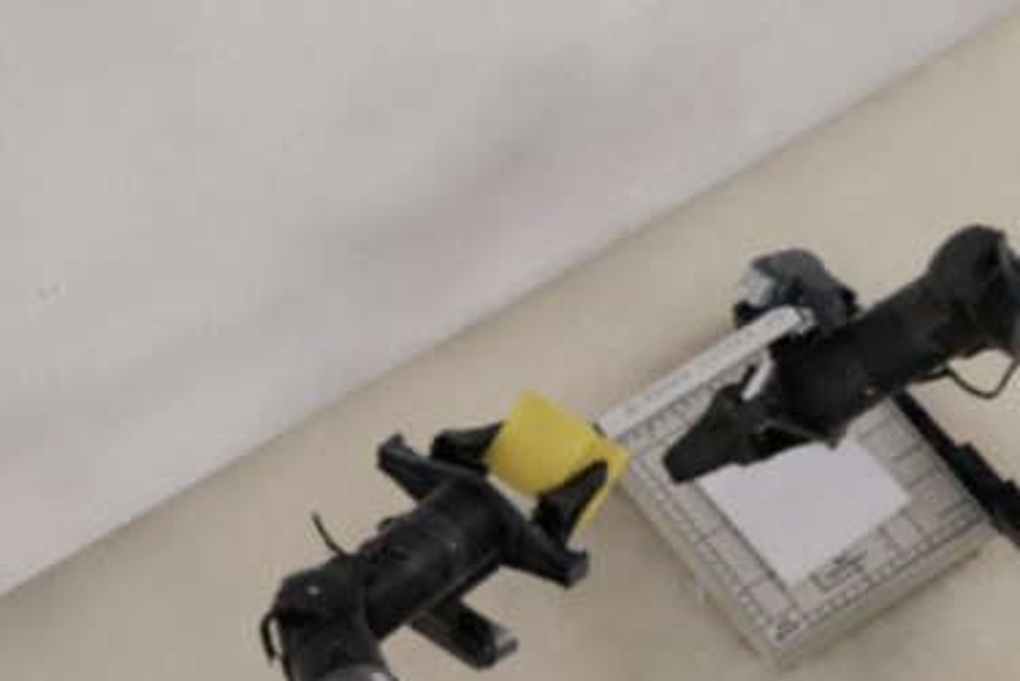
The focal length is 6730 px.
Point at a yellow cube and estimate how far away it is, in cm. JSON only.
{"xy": [541, 443], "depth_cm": 436.3}
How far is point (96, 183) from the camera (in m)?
4.247
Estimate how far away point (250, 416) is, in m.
4.568
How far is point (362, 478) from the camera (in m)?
4.587
